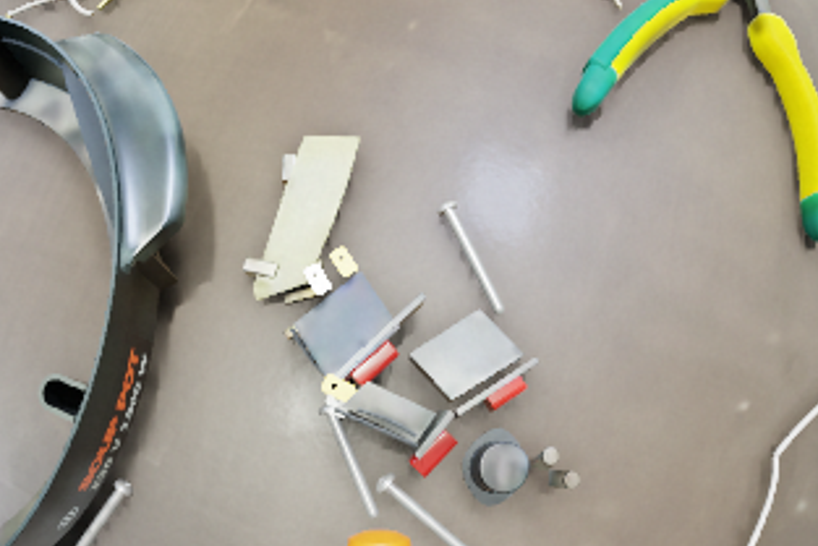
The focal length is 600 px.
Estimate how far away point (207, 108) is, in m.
0.208
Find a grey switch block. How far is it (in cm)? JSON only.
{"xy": [364, 325], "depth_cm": 17.3}
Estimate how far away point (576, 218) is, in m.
0.199
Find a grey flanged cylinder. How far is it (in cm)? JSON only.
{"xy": [497, 476], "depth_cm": 16.9}
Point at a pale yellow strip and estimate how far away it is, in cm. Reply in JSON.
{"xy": [296, 244], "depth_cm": 19.2}
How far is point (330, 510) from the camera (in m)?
0.183
